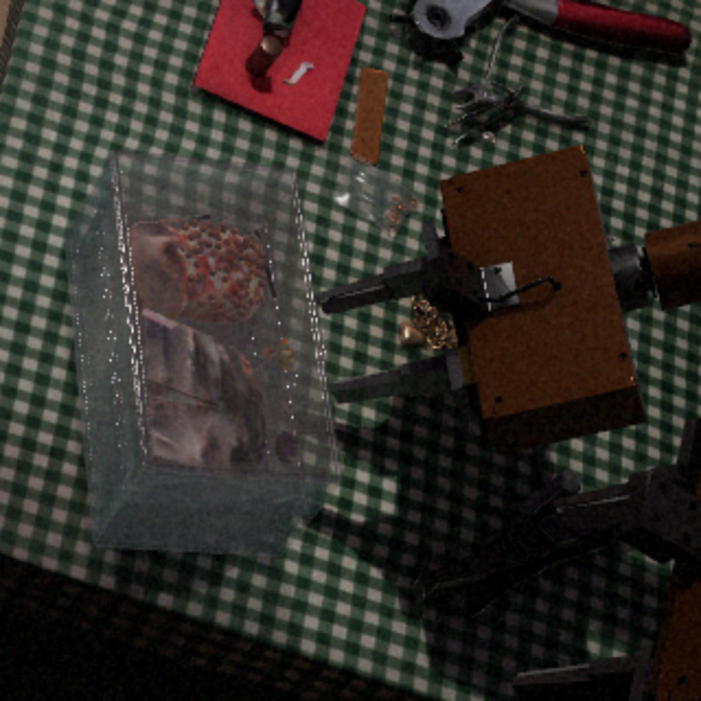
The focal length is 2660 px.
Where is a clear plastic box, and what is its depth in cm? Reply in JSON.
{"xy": [239, 307], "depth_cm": 144.5}
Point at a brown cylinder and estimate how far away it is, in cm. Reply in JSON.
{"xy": [253, 66], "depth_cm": 164.1}
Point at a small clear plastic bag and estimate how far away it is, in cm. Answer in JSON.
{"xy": [360, 178], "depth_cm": 163.5}
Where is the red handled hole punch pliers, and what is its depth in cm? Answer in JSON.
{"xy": [603, 18], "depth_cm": 175.2}
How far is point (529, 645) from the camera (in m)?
1.508
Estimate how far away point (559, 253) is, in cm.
144.6
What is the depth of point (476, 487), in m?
1.552
